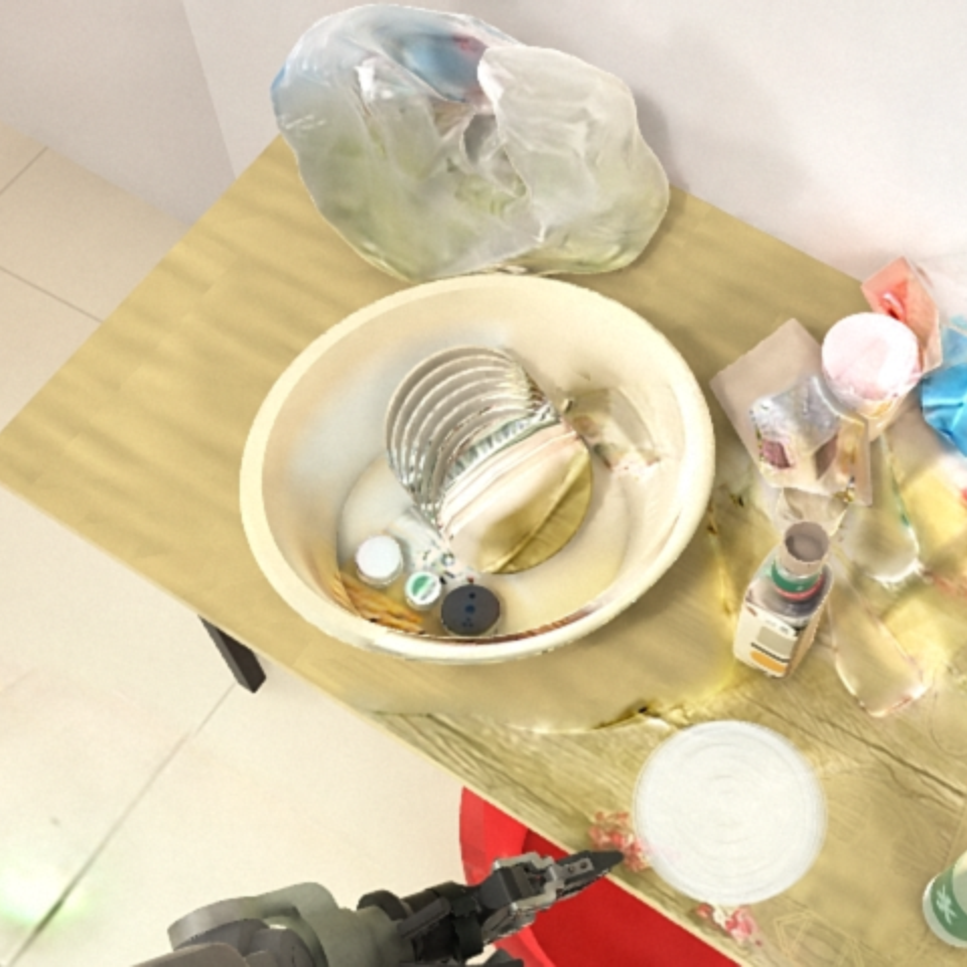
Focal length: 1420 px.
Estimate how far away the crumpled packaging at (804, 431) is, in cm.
123.4
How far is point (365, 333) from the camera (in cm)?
114.8
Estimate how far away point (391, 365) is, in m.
1.19
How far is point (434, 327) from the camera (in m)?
1.18
